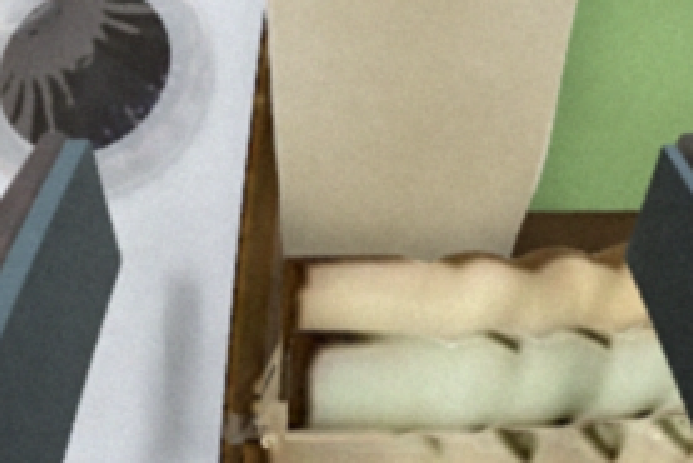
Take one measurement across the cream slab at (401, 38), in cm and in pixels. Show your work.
Actual size ≈ 4.9 cm
Opposite edges: (267, 38), (567, 38)
Size in pixels = 567 − 267 = 300 px
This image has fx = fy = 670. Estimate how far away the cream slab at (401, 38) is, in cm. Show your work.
Distance from the camera = focal length × actual size ÷ size in pixels = 670 × 4.9 ÷ 300 = 10.9 cm
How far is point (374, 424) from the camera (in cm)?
11.0
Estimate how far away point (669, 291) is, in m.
0.076
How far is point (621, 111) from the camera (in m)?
0.131
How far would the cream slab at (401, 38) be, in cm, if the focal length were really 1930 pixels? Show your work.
Distance from the camera = focal length × actual size ÷ size in pixels = 1930 × 4.9 ÷ 300 = 31.5 cm
